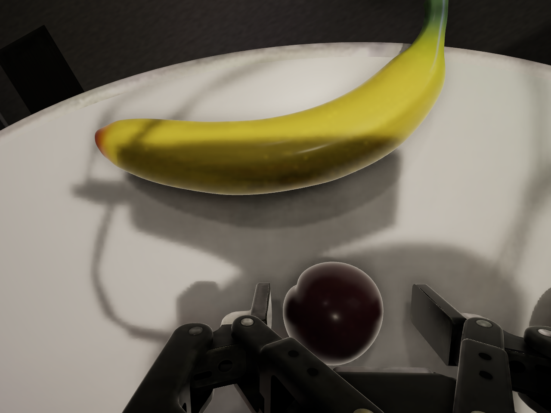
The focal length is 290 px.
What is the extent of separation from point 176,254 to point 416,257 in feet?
0.467

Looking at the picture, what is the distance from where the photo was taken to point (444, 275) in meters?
0.176

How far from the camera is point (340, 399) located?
0.228ft

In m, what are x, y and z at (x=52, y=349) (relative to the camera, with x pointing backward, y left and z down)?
(-0.185, 0.140, 0.090)

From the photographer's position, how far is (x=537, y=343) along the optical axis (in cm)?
10.1

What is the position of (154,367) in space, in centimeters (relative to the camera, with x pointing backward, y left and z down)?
(-8.7, 3.6, 4.8)

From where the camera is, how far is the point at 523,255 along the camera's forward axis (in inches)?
6.87

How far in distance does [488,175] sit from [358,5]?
123.1 cm

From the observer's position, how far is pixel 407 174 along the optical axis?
168mm

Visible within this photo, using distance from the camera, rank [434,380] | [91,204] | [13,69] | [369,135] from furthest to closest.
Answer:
[13,69]
[91,204]
[369,135]
[434,380]

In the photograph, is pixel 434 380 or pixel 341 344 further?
pixel 341 344

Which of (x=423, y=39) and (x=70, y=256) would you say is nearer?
(x=423, y=39)

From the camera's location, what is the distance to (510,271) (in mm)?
176

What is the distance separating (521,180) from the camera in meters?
0.168

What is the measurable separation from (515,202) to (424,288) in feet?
0.265

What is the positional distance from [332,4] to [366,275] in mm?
1275

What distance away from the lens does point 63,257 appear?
0.576 feet
